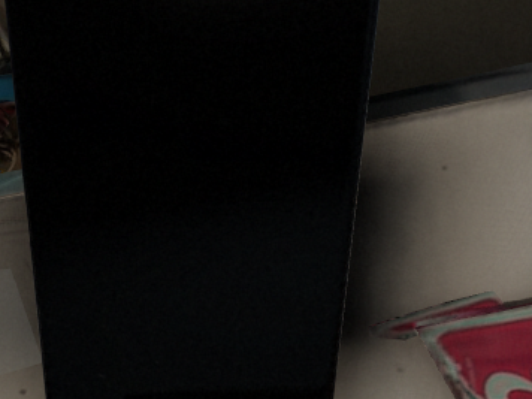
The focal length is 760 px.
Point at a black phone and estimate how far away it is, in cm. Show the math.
Position in the image: (224, 292)
Edges: (27, 224), (353, 224)
Apparent size = 353 - 27 = 326 px
True size ~ 7.5 cm
Distance from the camera = focal length * true size / apparent size = 760 * 7.5 / 326 = 17.5 cm
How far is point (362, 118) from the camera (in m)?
0.161
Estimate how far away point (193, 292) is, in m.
0.182
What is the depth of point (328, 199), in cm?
17.0
